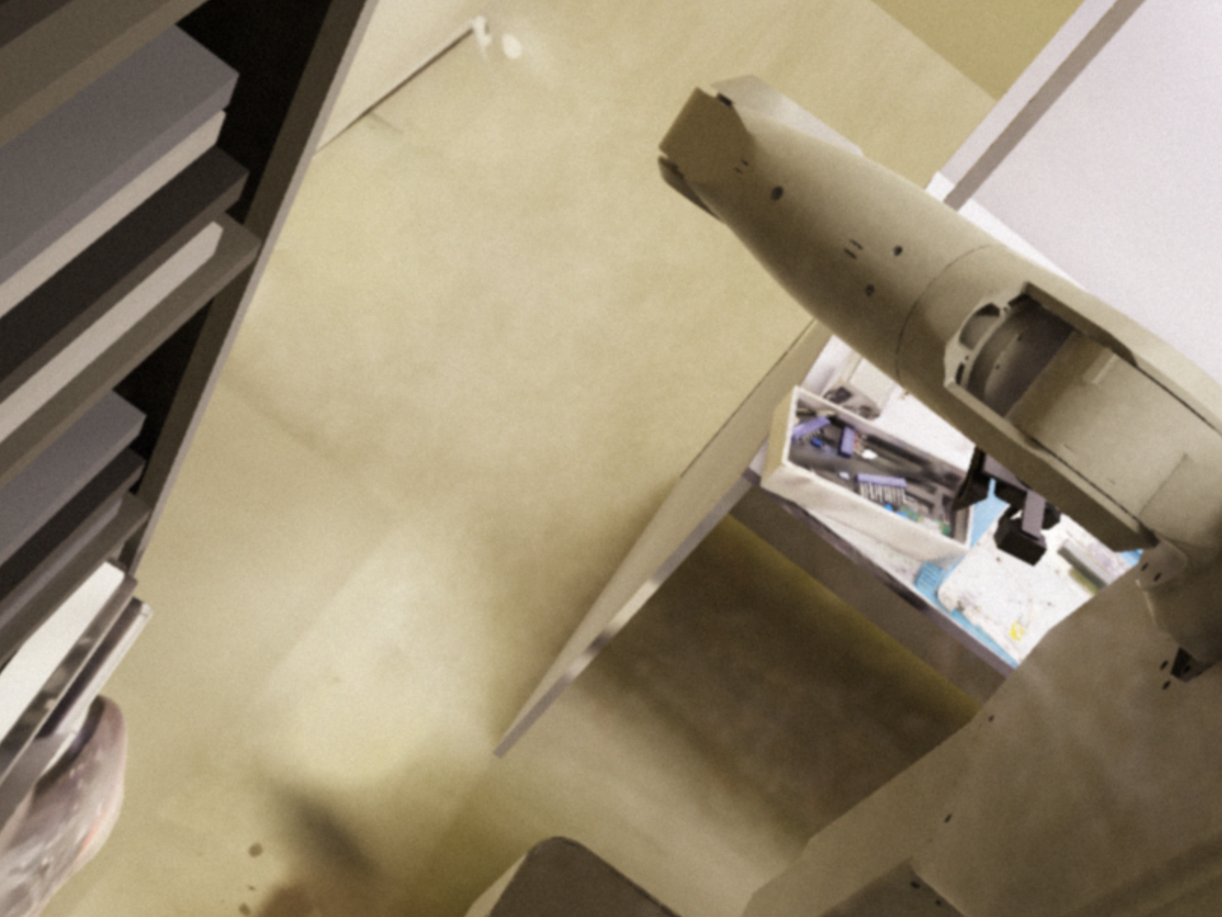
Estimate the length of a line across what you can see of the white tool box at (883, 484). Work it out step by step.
Actual size: about 23.0 cm
Edge pixels: (769, 432), (972, 525)
Size in pixels = sqrt((972 - 769)^2 + (525 - 432)^2) = 223 px
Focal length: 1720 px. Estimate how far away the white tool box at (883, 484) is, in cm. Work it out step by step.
Distance from the camera = focal length * actual size / size in pixels = 1720 * 23.0 / 223 = 177.4 cm
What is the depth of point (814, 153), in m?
1.175
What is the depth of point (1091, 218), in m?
2.052
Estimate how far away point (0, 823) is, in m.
1.364
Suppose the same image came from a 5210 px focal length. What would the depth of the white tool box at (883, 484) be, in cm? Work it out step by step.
Distance from the camera = focal length * actual size / size in pixels = 5210 * 23.0 / 223 = 537.4 cm
